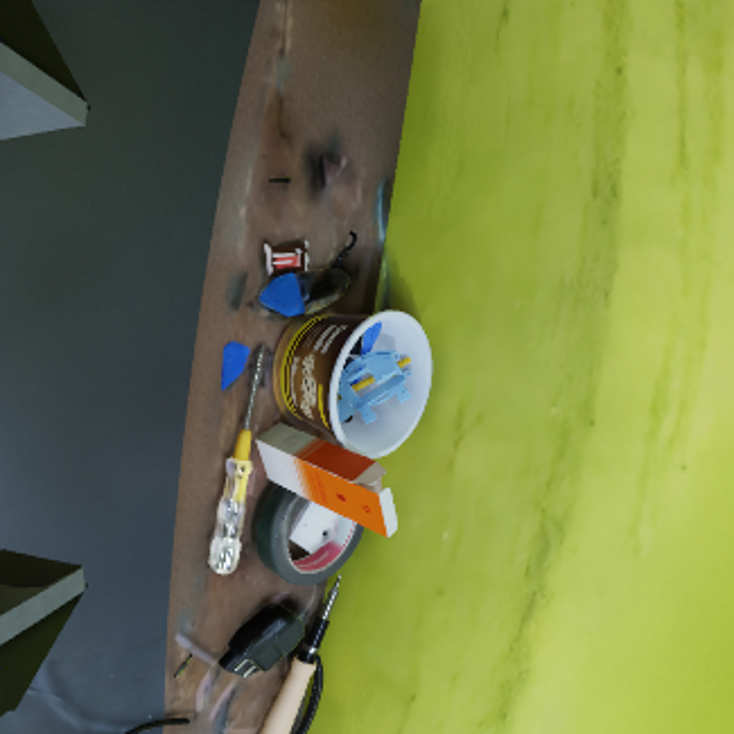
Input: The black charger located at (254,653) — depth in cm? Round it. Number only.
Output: 46
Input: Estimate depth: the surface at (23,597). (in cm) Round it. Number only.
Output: 11
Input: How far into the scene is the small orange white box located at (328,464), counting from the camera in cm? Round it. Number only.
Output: 41
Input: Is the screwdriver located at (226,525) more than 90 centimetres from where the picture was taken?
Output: No
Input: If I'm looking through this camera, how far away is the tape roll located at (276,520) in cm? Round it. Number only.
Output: 46
